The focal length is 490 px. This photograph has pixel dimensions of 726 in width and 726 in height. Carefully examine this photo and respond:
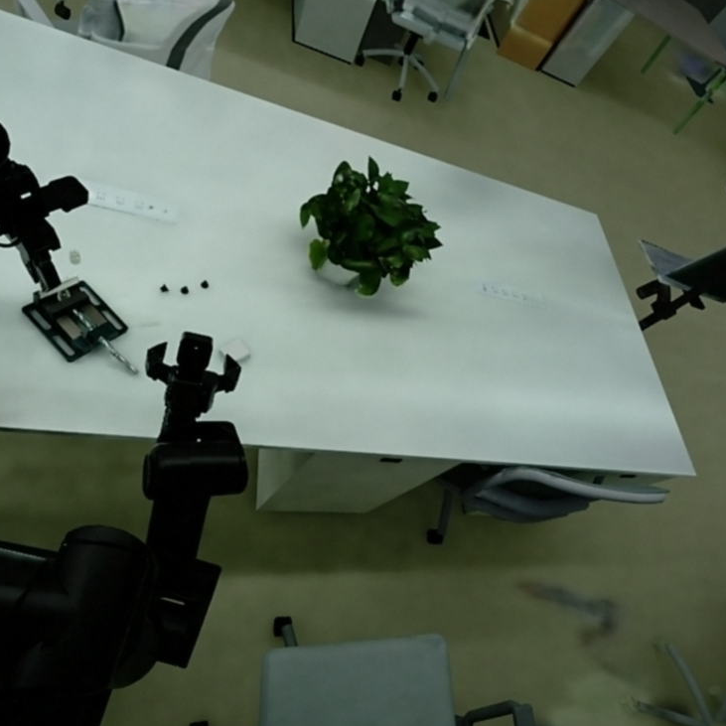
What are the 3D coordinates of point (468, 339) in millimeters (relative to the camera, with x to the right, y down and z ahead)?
(322, -73, 1488)

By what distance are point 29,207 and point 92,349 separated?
0.313 m

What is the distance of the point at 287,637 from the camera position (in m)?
1.500

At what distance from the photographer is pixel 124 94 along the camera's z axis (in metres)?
1.388

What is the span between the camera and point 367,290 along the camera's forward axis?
50.45 inches

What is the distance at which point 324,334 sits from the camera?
128.4 cm

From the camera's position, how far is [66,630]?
42.8cm

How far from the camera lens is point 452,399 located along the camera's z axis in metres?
1.355

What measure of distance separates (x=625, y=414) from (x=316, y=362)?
1.080 meters

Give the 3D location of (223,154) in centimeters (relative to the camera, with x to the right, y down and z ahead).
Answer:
(-40.6, -60.9, 143.5)

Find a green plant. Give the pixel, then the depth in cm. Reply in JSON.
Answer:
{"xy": [363, 231], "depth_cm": 117.7}

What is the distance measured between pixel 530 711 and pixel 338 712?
1.349 feet

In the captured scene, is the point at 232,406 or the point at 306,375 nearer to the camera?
the point at 232,406

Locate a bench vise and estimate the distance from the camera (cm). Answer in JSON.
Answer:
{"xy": [73, 341], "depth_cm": 100.1}

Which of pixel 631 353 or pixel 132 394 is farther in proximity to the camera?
pixel 631 353

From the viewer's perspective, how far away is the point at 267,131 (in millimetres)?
1556

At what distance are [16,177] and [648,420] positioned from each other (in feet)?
5.948

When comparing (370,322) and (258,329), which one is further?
(370,322)

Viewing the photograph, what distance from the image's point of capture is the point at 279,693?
1.051 meters
